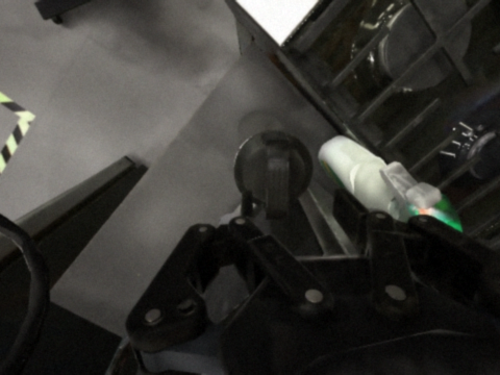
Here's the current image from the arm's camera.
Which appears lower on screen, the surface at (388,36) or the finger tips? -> the finger tips
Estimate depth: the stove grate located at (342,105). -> about 33.2 centimeters
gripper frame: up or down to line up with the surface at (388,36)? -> up
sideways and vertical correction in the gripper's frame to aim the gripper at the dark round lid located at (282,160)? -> left: 0.4 centimeters, up: 2.2 centimeters
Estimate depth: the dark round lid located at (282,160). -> about 18.5 centimeters
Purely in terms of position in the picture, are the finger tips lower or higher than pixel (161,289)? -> higher
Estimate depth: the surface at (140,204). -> about 47.1 centimeters
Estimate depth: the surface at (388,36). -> about 31.7 centimeters
